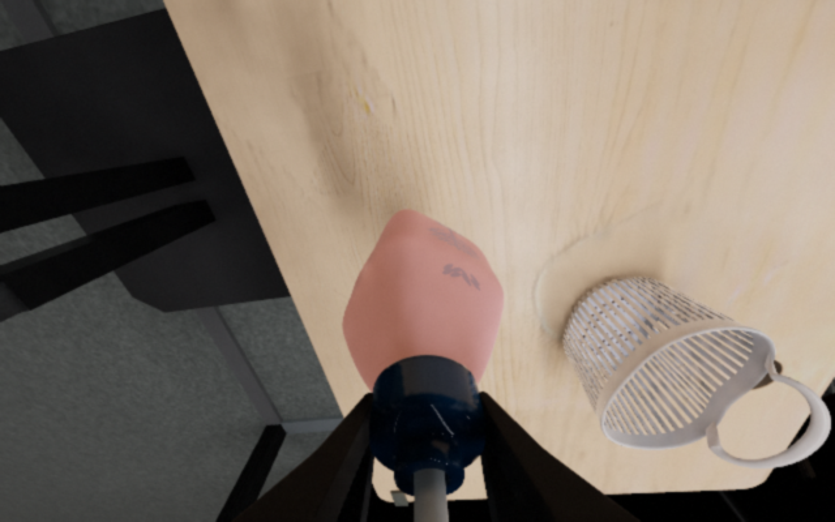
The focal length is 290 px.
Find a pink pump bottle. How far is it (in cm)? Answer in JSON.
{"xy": [429, 371], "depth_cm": 8.7}
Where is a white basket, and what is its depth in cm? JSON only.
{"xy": [647, 307], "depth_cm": 23.6}
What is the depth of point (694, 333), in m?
0.199
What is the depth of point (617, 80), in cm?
21.2
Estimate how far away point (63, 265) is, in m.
0.394
